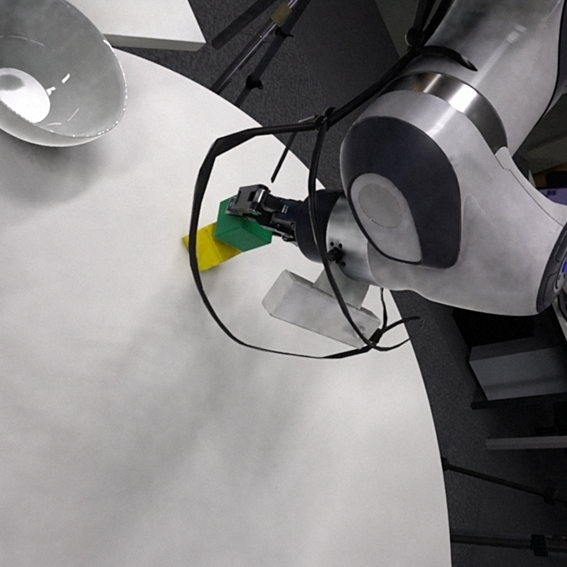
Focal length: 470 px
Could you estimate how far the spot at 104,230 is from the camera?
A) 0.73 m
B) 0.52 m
B)
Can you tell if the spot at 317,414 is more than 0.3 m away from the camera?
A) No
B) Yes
B)
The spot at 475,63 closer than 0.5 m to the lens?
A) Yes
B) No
A)
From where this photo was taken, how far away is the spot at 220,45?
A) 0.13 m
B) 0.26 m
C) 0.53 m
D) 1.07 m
D)
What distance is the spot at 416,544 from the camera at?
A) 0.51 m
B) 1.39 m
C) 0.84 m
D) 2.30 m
C)
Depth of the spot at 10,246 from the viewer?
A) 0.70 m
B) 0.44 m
B)
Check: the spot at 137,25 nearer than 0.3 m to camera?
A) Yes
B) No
B)
